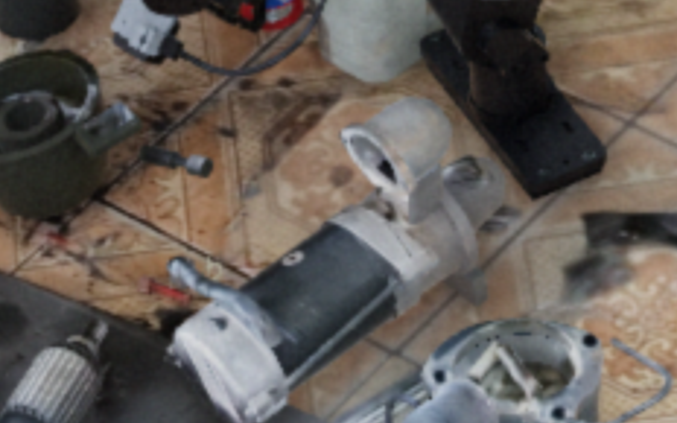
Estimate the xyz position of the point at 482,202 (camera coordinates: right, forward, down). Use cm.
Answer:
(11.0, 344.0, -0.7)

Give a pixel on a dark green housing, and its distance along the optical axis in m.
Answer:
(45, 112), 3.572 m

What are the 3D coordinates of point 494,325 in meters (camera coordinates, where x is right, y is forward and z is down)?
(0.115, 3.315, 0.084)

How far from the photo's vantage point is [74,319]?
348.9 centimetres

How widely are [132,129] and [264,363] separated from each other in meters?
0.260

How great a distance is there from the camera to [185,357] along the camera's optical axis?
338.0 cm

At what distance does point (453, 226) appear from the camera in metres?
3.405

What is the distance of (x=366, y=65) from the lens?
3.637 m

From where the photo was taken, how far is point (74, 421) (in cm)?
337.5

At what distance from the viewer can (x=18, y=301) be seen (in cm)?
350.8

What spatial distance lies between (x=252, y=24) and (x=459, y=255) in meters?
0.360

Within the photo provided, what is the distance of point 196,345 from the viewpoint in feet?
10.974

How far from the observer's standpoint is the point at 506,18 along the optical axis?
347.6 cm

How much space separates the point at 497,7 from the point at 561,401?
1.203 feet
